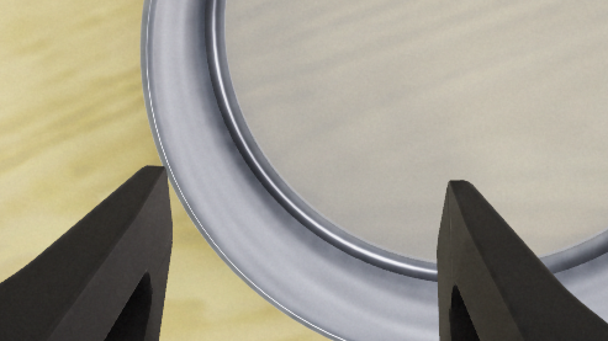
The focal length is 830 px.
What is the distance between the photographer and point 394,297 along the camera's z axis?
0.232m

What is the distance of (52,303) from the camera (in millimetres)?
78

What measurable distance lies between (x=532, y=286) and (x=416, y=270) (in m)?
0.158

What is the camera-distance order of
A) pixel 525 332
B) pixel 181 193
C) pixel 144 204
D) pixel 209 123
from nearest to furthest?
pixel 525 332 → pixel 144 204 → pixel 181 193 → pixel 209 123

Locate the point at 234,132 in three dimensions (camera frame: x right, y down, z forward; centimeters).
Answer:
(-1.9, -1.1, 23.3)

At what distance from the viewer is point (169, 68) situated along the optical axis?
20.2cm

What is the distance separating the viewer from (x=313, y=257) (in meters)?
0.233

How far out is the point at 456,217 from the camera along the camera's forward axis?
0.346 feet

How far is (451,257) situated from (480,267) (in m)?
0.017

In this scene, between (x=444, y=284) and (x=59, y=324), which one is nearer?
(x=59, y=324)

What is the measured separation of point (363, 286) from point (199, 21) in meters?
0.085

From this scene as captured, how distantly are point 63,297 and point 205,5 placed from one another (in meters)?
0.151

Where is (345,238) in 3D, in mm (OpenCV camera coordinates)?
(12, 20, 241)

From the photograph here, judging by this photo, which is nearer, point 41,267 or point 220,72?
point 41,267

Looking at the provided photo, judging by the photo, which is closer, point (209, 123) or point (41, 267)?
point (41, 267)

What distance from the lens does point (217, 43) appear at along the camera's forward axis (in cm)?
22.4

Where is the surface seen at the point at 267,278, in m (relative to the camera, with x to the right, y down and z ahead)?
(-0.009, 0.028, 0.213)

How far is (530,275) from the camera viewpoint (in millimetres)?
86

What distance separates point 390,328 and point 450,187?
0.115 meters

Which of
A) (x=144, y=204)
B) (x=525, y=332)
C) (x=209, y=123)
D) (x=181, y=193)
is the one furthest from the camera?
(x=209, y=123)

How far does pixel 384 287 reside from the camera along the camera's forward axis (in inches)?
9.24

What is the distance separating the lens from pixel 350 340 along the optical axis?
21.1cm

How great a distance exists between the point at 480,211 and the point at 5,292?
5.5cm
